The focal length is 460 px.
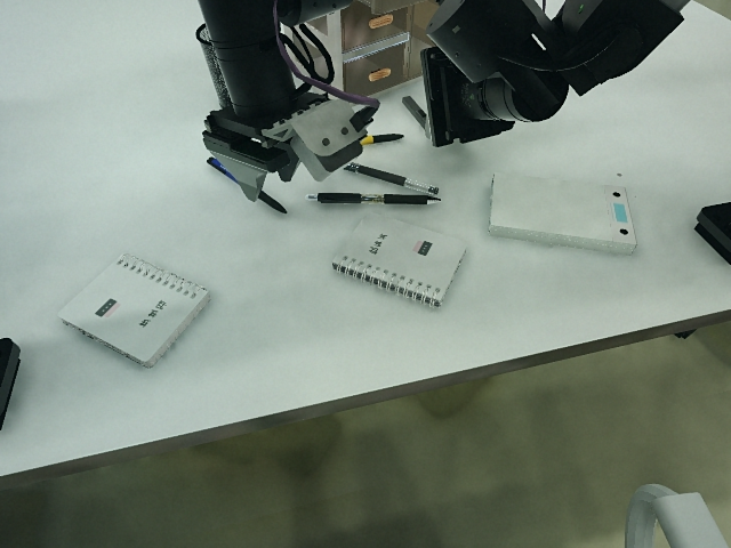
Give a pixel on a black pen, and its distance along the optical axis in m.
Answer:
(343, 199), 0.513 m

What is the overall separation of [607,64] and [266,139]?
265 millimetres

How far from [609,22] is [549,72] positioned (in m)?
0.06

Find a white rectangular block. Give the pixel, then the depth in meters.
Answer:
(549, 201), 0.495 meters

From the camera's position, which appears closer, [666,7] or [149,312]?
[666,7]

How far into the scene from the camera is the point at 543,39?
35.7 cm

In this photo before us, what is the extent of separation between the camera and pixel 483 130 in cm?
50.7

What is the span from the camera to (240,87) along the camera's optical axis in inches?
14.80

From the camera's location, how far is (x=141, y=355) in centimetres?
38.2

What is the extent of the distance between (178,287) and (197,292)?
0.02 m

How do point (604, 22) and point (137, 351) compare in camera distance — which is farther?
point (137, 351)

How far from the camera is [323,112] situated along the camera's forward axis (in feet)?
1.16

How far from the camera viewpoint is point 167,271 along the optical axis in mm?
441

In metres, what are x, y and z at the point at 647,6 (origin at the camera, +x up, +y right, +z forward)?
(0.187, 0.197, 0.323)

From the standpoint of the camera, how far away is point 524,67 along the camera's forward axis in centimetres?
37.5

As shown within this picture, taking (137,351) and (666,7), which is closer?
(666,7)

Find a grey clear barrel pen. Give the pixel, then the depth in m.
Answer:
(395, 177), 0.534 m

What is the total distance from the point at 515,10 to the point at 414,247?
8.45 inches

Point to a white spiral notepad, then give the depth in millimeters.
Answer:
[158,303], 416 millimeters

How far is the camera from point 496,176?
52.3 centimetres

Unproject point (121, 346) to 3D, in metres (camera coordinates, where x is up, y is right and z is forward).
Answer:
(-0.061, -0.204, 0.387)
